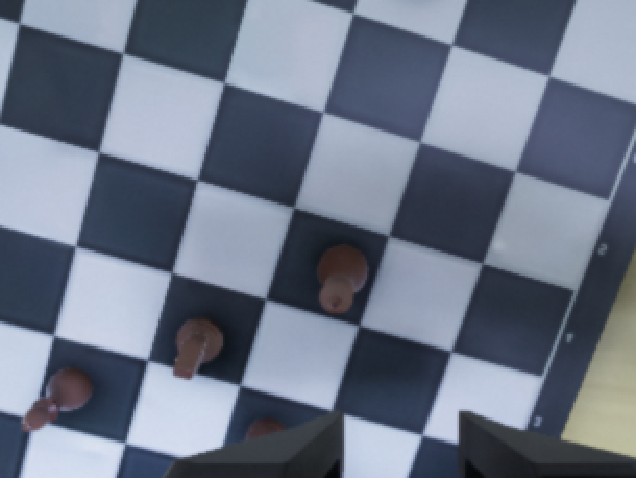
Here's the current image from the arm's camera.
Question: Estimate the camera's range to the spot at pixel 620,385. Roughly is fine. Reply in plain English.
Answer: The range from the camera to the spot at pixel 620,385 is 0.25 metres.

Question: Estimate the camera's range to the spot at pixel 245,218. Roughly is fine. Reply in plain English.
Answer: The range from the camera to the spot at pixel 245,218 is 0.23 metres.

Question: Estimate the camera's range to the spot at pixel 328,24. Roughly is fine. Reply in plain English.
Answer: The range from the camera to the spot at pixel 328,24 is 0.21 metres.

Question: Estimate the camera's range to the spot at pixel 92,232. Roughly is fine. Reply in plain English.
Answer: The range from the camera to the spot at pixel 92,232 is 0.24 metres.

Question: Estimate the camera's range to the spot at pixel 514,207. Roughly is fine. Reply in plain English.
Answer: The range from the camera to the spot at pixel 514,207 is 0.22 metres.

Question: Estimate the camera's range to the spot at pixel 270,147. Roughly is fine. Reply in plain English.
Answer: The range from the camera to the spot at pixel 270,147 is 0.22 metres.

